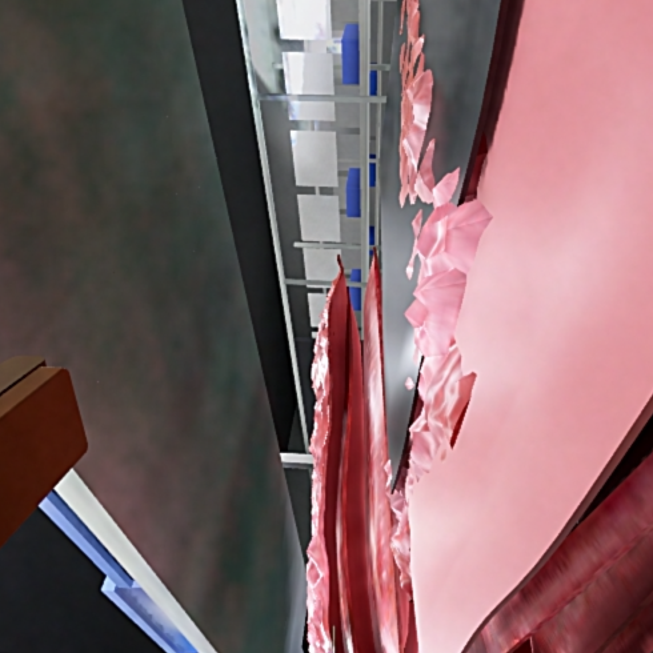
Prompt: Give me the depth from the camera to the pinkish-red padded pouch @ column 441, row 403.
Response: Looks like 5.5in.

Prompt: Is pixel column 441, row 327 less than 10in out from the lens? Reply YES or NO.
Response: YES

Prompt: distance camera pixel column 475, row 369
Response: Looks like 4.6in.

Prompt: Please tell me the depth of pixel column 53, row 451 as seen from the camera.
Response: It's about 2.5in away.

